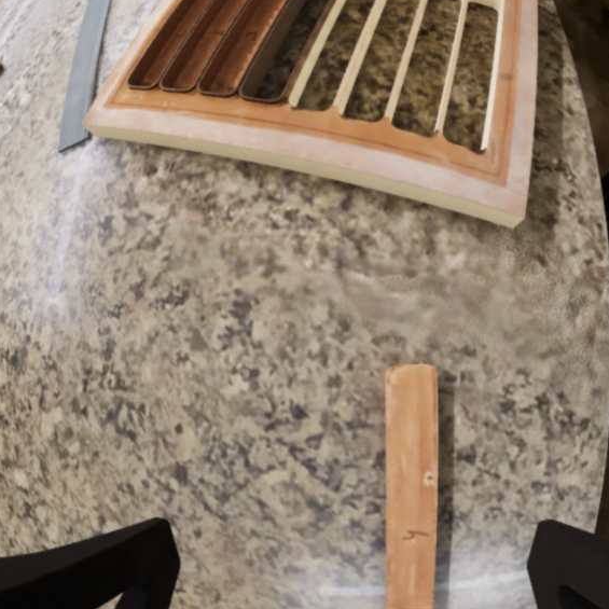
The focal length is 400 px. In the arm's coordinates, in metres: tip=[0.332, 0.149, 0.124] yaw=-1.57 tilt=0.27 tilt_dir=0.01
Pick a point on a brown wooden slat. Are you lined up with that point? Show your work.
Brown wooden slat: pixel (420, 434)
Going straight down, the gripper lands at: (355, 457)
Error right in the image ~ 0.026 m
Error up in the image ~ 0.011 m
Image right, in the arm's axes = (cos(yaw), sin(yaw)) = (cos(-1.57), sin(-1.57)) = (0.001, -1.000)
Image up, in the arm's axes = (-sin(yaw), cos(yaw)) = (1.000, 0.001)
Move = error right * image right + error up * image up = 0.026 * (0.001, -1.000) + 0.011 * (1.000, 0.001) = (0.011, -0.026) m
Target = tip + move = (0.332, 0.149) + (0.011, -0.026) = (0.343, 0.123) m
Length of the move = sqrt(0.011**2 + (-0.026)**2) = 0.028 m
Lined up (within 0.02 m)? 0.028 >= 0.02, so no
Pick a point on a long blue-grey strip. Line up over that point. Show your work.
Long blue-grey strip: pixel (96, 10)
Going straight down, the gripper lands at: (355, 457)
Error right in the image ~ -0.200 m
Error up in the image ~ 0.285 m
Image right, in the arm's axes = (cos(yaw), sin(yaw)) = (cos(-1.57), sin(-1.57)) = (0.001, -1.000)
Image up, in the arm's axes = (-sin(yaw), cos(yaw)) = (1.000, 0.001)
Move = error right * image right + error up * image up = -0.200 * (0.001, -1.000) + 0.285 * (1.000, 0.001) = (0.285, 0.200) m
Target = tip + move = (0.332, 0.149) + (0.285, 0.200) = (0.617, 0.349) m
Length of the move = sqrt(0.285**2 + 0.200**2) = 0.348 m
Lined up to begin with (within 0.02 m)? 0.348 >= 0.02, so no
